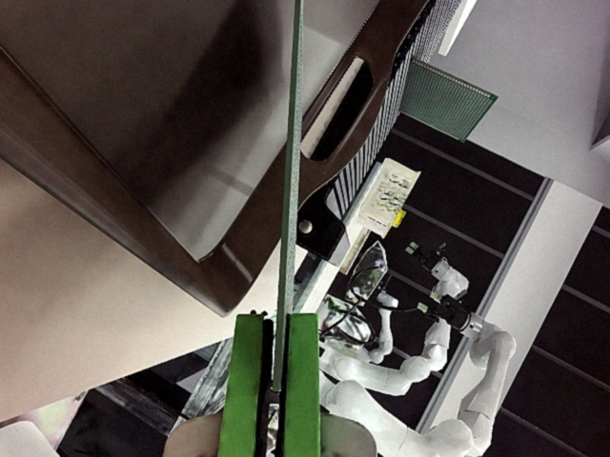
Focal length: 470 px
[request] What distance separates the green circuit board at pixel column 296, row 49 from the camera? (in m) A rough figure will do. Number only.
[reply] 0.12
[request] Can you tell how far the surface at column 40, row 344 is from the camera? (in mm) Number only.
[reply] 142
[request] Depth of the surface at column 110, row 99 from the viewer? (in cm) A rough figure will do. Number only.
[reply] 11
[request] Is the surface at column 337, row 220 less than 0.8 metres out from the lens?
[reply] Yes
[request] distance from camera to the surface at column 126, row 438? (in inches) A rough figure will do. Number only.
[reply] 61
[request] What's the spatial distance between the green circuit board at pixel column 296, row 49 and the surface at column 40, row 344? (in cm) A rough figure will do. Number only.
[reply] 12
